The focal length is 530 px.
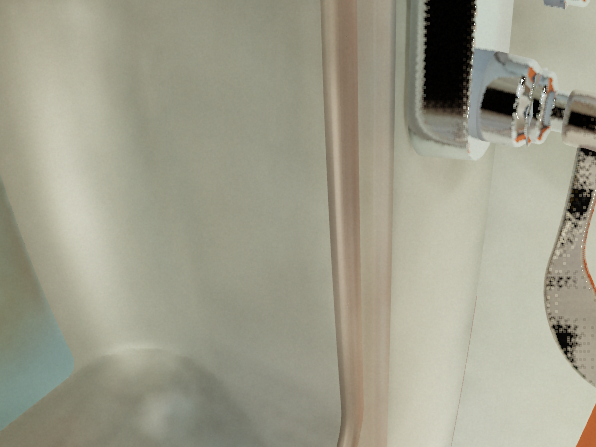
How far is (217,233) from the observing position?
0.192 m

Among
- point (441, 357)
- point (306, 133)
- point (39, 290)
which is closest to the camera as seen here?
point (306, 133)

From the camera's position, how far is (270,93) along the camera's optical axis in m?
0.147

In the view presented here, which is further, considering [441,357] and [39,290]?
[441,357]

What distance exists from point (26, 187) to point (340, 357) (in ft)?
0.441

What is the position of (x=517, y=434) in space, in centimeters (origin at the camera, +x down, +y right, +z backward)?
(17.0, 16.9, -36.9)

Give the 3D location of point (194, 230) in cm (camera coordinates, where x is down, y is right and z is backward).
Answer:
(0.3, -4.0, -19.9)

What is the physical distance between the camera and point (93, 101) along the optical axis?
0.597 feet

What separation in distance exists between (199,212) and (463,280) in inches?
6.62

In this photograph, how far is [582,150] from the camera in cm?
15.0

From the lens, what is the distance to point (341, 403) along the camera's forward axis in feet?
0.663

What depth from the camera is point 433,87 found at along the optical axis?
0.156 meters

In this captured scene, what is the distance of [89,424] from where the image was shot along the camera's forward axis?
229 mm

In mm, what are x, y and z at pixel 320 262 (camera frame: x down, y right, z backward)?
(12, 7, -168)

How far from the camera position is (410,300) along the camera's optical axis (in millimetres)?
223

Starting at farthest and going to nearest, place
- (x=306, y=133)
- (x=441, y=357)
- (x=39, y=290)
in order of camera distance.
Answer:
(x=441, y=357) > (x=39, y=290) > (x=306, y=133)

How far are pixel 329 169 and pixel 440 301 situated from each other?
0.143m

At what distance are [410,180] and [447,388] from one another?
20.7cm

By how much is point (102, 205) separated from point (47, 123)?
41 millimetres

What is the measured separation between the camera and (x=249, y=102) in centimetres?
15.3

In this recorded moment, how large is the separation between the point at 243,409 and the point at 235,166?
0.125 metres

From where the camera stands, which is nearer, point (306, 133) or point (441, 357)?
point (306, 133)
